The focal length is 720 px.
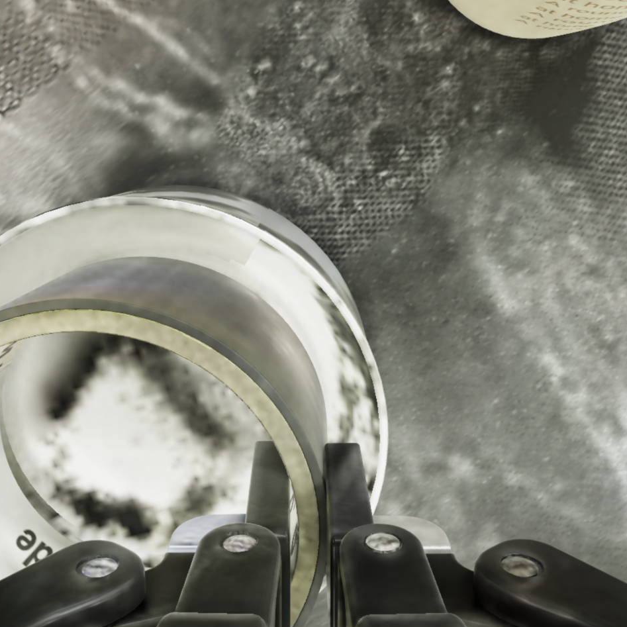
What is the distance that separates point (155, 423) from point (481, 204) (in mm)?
119

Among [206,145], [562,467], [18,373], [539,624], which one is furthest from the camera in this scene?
[562,467]

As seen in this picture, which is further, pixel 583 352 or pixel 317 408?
pixel 583 352

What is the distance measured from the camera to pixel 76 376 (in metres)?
0.198

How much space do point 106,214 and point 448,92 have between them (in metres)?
0.111

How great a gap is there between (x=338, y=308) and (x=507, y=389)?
0.094 m

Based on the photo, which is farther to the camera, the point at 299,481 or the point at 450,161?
the point at 450,161

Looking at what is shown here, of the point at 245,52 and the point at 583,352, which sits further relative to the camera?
the point at 583,352

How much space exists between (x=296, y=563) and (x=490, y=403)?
123 millimetres

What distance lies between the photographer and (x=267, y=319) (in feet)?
0.523

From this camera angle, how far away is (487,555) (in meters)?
0.099

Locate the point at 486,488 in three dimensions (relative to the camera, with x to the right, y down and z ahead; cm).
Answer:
(5.9, 5.9, 24.6)

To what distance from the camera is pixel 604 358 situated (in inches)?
9.31

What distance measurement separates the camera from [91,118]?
21.7 centimetres

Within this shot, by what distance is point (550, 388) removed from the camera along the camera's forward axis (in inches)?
9.38

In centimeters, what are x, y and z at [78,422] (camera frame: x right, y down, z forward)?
(-6.6, 3.0, 20.1)

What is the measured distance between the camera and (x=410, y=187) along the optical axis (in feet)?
0.733

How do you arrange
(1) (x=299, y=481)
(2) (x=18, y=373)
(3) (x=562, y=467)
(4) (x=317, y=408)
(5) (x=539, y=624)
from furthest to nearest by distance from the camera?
1. (3) (x=562, y=467)
2. (2) (x=18, y=373)
3. (4) (x=317, y=408)
4. (1) (x=299, y=481)
5. (5) (x=539, y=624)

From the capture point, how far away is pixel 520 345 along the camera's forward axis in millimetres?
235

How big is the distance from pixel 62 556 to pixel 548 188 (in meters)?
0.180

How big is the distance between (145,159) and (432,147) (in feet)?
0.289

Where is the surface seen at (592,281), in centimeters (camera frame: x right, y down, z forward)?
(8.9, -1.0, 23.1)

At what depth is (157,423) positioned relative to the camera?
201mm
